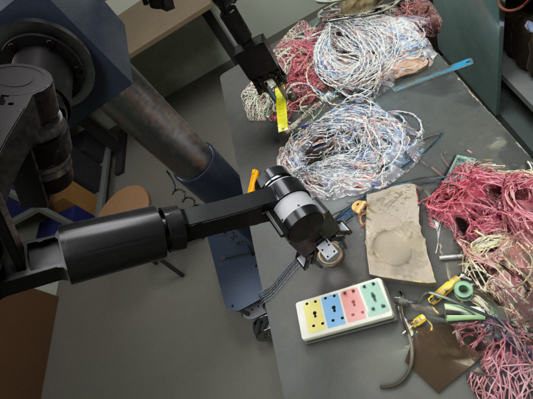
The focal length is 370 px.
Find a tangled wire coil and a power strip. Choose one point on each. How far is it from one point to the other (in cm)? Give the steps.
Tangled wire coil: pixel (390, 143), depth ≈ 92.2 cm
Power strip: pixel (370, 295), depth ≈ 77.6 cm
Gap in the image plane ≈ 35.5 cm
Depth gap = 92.2 − 77.6 = 14.6 cm
Total distance = √(gap in the image plane² + depth gap²) = √(35.5² + 14.6²) = 38.4 cm
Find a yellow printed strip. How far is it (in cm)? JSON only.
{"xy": [280, 108], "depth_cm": 113.1}
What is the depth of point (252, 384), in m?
1.587
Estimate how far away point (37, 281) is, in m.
0.377
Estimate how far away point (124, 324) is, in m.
2.079
